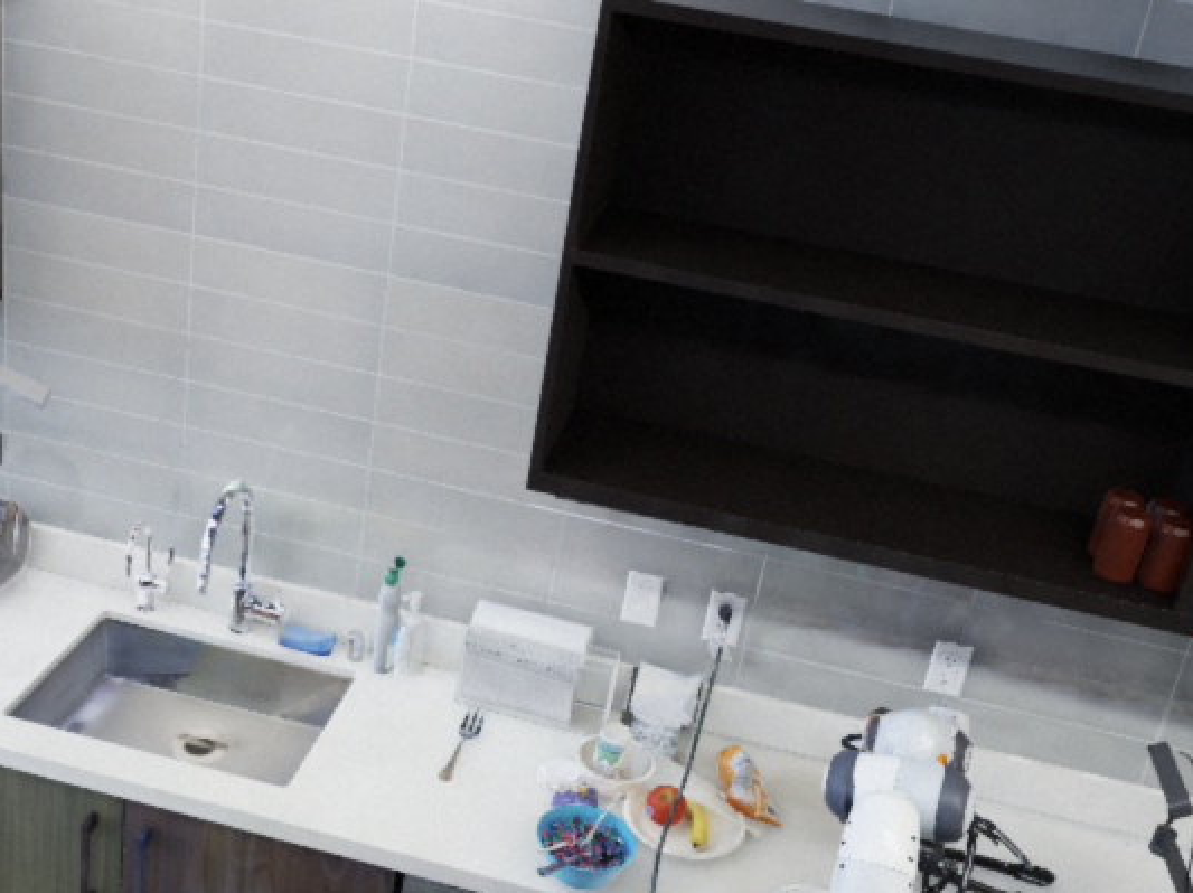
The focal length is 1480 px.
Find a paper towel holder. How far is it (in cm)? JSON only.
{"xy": [576, 708], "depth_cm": 294.6}
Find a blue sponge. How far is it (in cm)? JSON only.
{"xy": [289, 634], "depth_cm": 311.6}
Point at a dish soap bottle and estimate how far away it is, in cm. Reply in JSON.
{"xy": [379, 661], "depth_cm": 304.4}
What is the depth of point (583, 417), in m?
2.790
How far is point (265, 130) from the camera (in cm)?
276.7
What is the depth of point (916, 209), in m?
2.557
